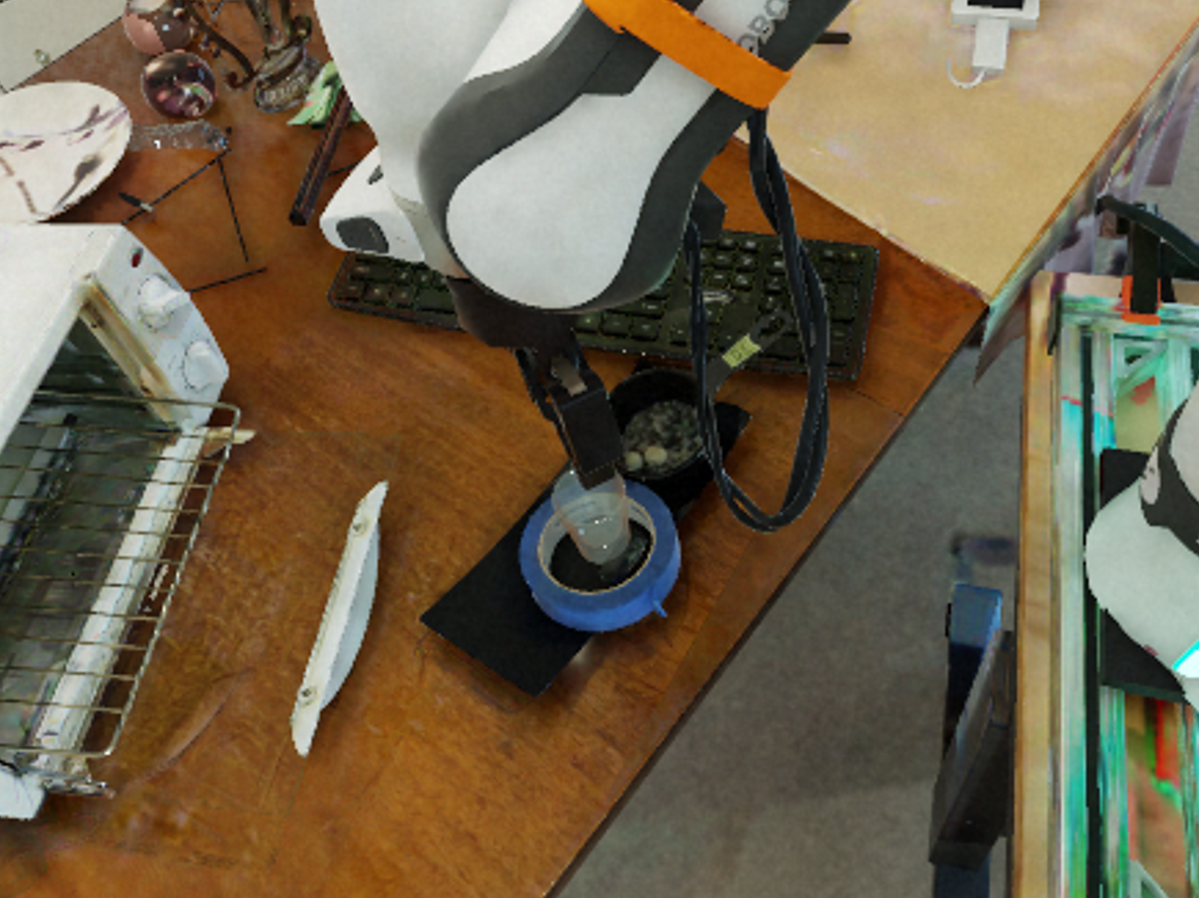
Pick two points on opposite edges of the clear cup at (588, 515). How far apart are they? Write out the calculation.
Actual size ≈ 4.6 cm
Opposite edges: (559, 519), (628, 511)
Size in pixels = √((628 − 559)² + (519 − 511)²) = 69 px
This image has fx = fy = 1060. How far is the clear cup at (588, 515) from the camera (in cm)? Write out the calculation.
Depth = focal length × actual size ÷ size in pixels = 1060 × 4.6 ÷ 69 = 70.7 cm
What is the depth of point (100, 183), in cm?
106.8
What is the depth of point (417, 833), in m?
0.66
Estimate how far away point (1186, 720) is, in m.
0.67
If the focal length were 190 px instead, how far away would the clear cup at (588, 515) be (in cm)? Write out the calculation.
Depth = focal length × actual size ÷ size in pixels = 190 × 4.6 ÷ 69 = 12.7 cm
